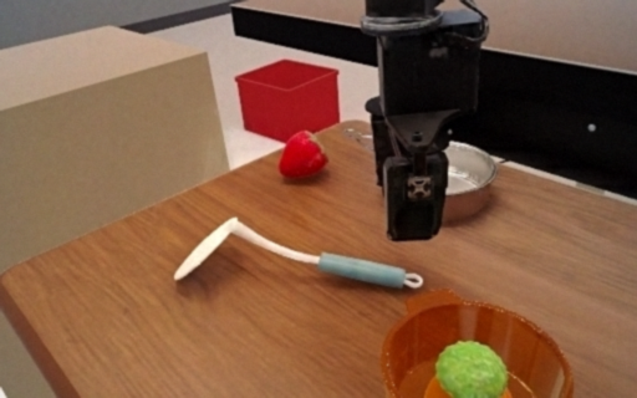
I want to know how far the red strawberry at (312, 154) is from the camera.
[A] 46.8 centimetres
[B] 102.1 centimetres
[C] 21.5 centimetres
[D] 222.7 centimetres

A

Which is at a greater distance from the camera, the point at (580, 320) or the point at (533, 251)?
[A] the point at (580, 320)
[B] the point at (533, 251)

B

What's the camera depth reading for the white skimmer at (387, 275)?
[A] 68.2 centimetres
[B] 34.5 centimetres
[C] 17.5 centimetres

B

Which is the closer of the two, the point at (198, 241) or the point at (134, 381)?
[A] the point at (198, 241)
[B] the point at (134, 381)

B

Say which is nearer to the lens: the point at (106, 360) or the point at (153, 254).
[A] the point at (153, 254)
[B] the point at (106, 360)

B

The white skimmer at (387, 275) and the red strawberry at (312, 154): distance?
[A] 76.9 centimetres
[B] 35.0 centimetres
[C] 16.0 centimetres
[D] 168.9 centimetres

C

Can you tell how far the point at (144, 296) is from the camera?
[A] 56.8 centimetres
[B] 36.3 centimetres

B

